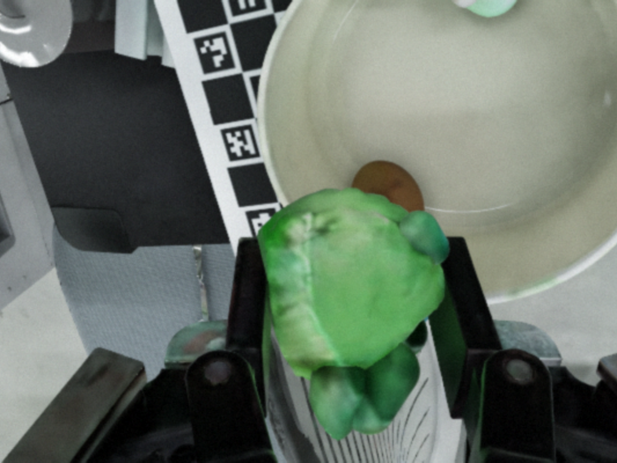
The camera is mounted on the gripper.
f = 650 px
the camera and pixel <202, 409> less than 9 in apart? Yep.
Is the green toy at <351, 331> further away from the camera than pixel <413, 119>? Nope.
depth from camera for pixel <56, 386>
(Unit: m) It's about 1.689 m away.
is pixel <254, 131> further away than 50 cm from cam Nope.
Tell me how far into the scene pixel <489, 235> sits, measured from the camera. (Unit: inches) 10.4 in from the camera.
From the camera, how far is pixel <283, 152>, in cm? Roughly 23.3 cm from the viewpoint.
